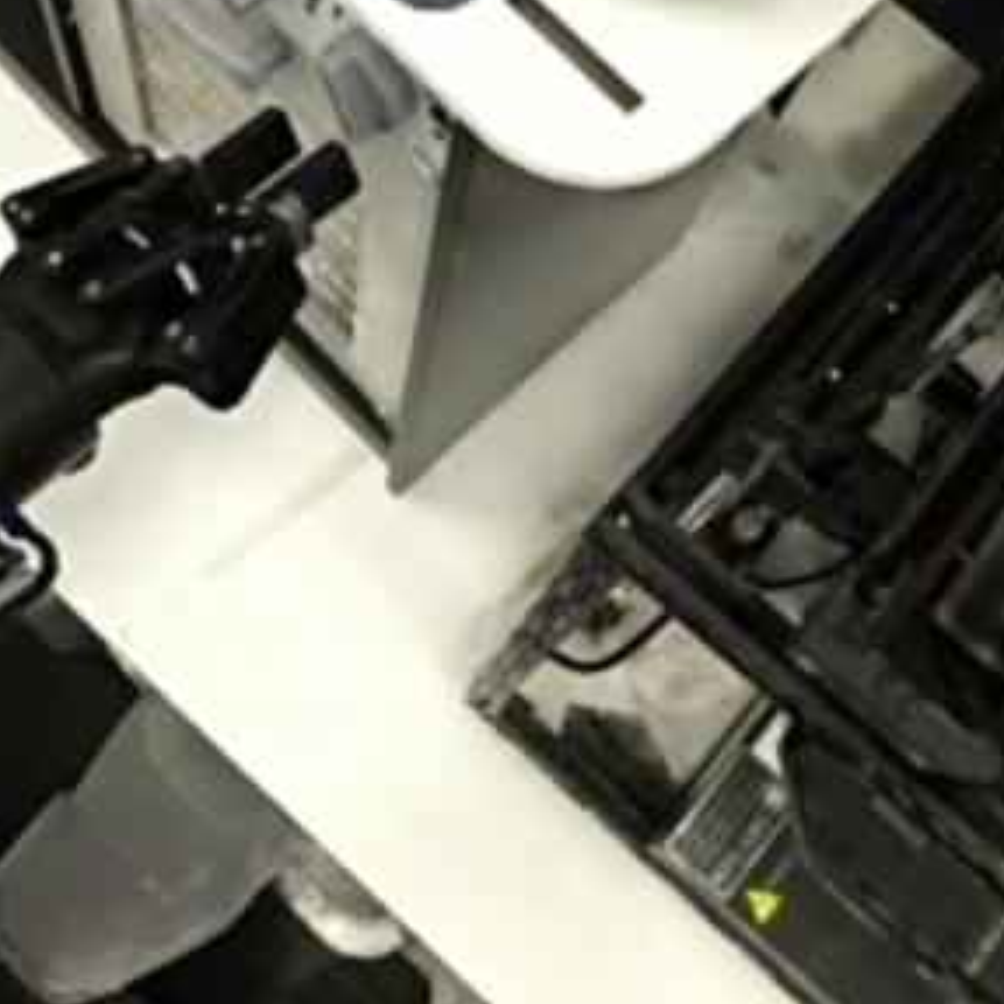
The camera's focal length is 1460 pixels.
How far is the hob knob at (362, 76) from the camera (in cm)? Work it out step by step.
Real size ≈ 3.9 cm
Endpoints: (340, 31), (388, 128)
Size in pixels = √((388 - 340)² + (128 - 31)²) = 108 px
Depth = focal length · real size / size in pixels = 1460 · 3.9 / 108 = 52.7 cm
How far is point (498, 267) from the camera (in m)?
0.679
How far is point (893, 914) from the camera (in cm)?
50.1
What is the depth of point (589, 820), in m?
0.919
